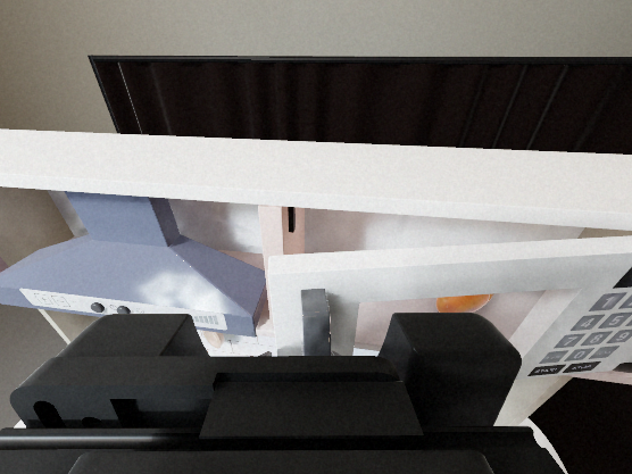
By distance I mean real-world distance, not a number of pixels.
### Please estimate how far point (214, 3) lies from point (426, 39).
About 993 mm.

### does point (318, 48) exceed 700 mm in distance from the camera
Yes.

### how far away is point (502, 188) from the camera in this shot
About 165 mm.

